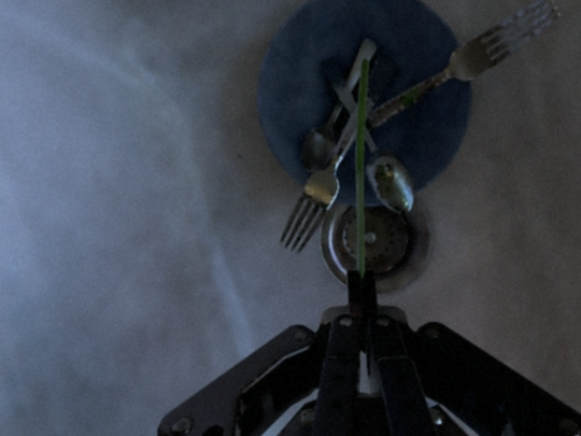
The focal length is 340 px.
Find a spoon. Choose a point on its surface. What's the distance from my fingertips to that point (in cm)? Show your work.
Where the fingertips would meet: pixel (360, 286), depth ≈ 18.3 cm
Spoon: pixel (387, 177), depth ≈ 27.1 cm
Ahead = object depth - fingertip depth = 27.1 - 18.3 = 8.8 cm
Right of the fingertips ≈ 2.6 cm
Down from the fingertips ≈ -6.6 cm
Straight-line distance = √(ahead² + right² + down²) = √(8.8² + 2.6² + (-6.6)²) = 11.3 cm
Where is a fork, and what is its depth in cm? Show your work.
Location: (472, 67)
Opposite edges: (453, 52), (469, 79)
Apparent span = √((469 - 453)² + (79 - 52)²) = 31 px
Physical span ≈ 2.4 cm
Distance from the camera = focal length · physical span / apparent span = 340 · 2.4 / 31 = 26.3 cm
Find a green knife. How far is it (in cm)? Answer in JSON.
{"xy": [366, 69], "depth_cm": 23.3}
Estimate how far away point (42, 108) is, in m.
0.214
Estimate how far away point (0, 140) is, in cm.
18.3
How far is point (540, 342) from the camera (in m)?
0.351
